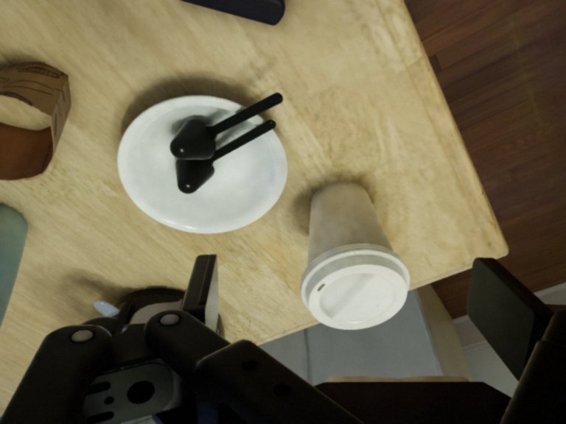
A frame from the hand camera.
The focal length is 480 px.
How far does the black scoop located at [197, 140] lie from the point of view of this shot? 37.6 centimeters.
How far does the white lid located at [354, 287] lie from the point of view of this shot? 38.2 centimeters.
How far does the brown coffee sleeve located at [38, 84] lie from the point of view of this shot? 34.3 centimeters.
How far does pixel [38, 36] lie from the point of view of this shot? 35.2 centimeters.
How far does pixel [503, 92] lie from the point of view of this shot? 140.4 centimeters.
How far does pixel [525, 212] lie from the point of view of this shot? 174.1 centimeters.
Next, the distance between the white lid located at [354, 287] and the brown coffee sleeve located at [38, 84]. 28.1 centimeters.
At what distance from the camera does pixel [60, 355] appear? 9.7 centimeters.
